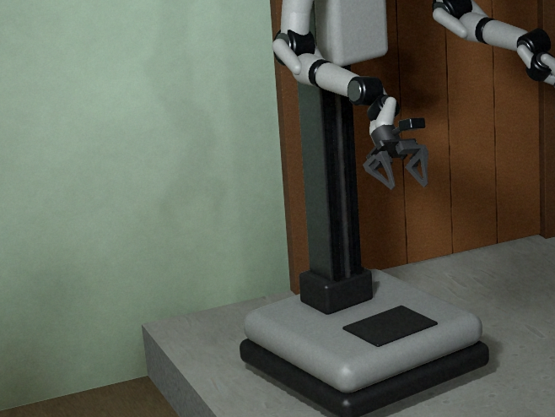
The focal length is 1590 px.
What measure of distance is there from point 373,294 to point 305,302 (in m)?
0.19

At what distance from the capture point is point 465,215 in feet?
16.35

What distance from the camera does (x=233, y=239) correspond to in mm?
4729

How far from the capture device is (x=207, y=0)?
4467 mm

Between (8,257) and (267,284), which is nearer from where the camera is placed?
(8,257)

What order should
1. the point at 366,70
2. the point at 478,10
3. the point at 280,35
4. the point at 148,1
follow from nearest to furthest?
the point at 280,35 → the point at 478,10 → the point at 148,1 → the point at 366,70

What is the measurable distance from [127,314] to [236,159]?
0.56 meters

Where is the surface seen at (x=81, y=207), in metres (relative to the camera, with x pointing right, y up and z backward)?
(-0.557, 0.004, -4.514)

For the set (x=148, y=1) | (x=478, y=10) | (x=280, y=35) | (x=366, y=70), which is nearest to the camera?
(x=280, y=35)

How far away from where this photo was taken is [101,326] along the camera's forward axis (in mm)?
4653

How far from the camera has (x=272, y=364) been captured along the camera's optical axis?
4.17 metres

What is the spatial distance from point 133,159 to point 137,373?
0.67 metres

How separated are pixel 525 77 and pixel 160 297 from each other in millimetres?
1316

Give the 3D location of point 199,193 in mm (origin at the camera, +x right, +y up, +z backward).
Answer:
(-228, 43, -4641)

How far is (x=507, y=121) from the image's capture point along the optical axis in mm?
4936

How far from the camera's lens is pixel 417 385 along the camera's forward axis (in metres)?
4.05

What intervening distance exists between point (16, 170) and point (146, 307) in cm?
59.4

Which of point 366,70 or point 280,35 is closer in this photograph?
point 280,35

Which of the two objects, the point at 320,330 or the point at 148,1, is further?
the point at 148,1

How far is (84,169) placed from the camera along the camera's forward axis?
4.48 m

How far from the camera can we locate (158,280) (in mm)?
4677

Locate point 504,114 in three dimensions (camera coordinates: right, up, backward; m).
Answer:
(0.706, 0.292, -4.925)

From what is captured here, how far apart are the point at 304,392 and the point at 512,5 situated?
1470 mm
